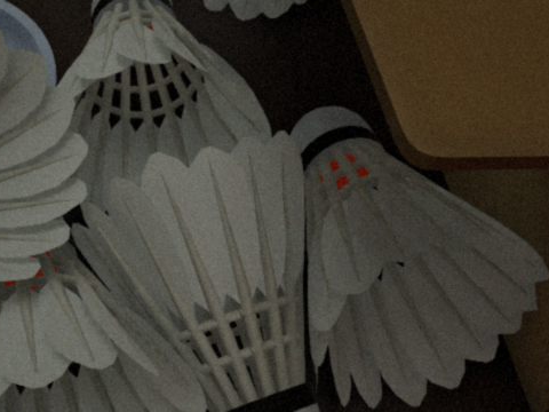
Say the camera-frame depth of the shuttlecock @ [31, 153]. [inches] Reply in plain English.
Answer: It's about 7.7 inches away.
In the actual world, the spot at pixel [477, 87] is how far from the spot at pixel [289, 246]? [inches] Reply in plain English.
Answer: 3.8 inches or so.
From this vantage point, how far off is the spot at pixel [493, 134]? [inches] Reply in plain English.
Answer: Roughly 4.0 inches from the viewpoint.
